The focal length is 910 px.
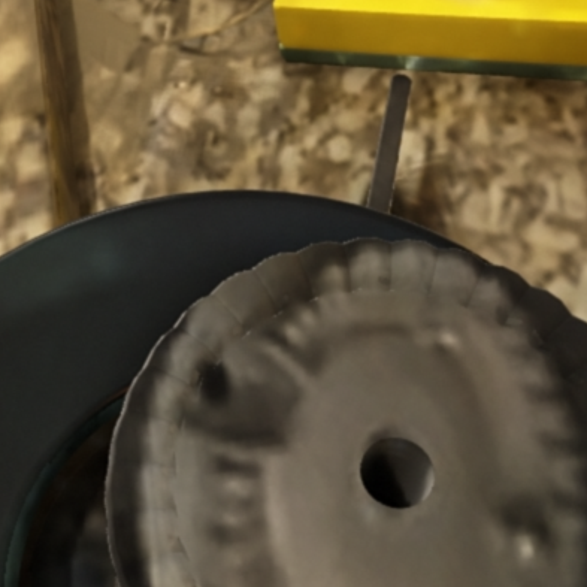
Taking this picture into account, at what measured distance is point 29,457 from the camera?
0.147 metres

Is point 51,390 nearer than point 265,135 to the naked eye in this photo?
Yes

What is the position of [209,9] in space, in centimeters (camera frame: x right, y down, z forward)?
(-2.7, -9.2, 30.2)

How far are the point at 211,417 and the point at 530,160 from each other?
16.6 centimetres

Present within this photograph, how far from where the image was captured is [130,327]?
159 mm

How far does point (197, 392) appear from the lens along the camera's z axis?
129mm

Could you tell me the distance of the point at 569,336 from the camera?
0.134m

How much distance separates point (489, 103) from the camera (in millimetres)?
272

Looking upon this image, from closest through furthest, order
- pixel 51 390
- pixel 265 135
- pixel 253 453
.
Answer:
1. pixel 253 453
2. pixel 51 390
3. pixel 265 135

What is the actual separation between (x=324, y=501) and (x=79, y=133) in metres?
0.194

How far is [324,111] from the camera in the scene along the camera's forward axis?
0.278m

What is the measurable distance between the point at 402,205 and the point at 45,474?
0.472 ft

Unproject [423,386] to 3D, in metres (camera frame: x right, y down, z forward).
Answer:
(0.018, 0.013, 0.130)

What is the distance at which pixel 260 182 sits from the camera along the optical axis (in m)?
0.268

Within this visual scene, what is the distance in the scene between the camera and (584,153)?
0.857ft

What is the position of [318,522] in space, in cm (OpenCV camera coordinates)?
(0.3, 3.0, 11.9)

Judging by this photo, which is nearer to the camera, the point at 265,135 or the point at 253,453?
the point at 253,453

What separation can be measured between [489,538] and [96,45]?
23.1 centimetres

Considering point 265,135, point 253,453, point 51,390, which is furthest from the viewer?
point 265,135

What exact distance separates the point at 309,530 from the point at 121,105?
0.199 meters

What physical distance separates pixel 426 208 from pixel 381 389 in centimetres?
13.6

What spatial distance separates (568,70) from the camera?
27.0cm
